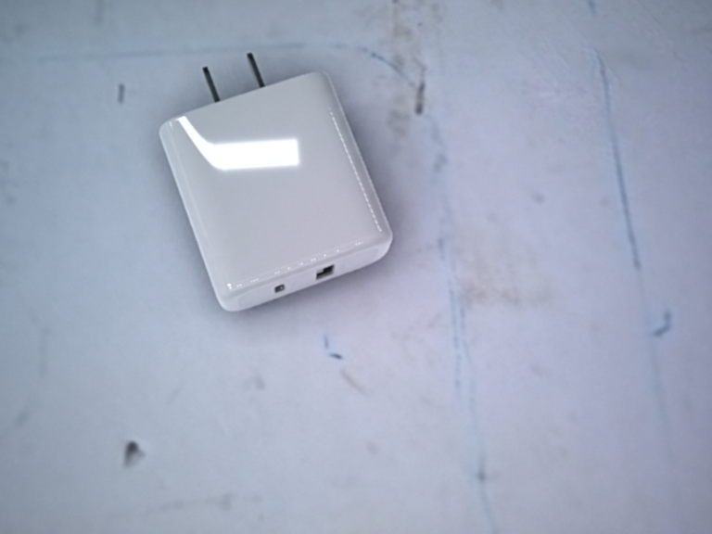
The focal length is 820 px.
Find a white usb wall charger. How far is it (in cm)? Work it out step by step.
Location: (311, 201)
Edges: (242, 94), (311, 285)
Size in the image = √((311 − 242)² + (285 − 94)²) = 203 px
Physical size ≈ 5.2 cm
Distance from the camera = focal length × physical size ÷ size in the image = 820 × 5.2 ÷ 203 = 21.0 cm
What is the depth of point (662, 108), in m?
0.248
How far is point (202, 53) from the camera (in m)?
0.242
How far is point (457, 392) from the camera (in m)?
0.225
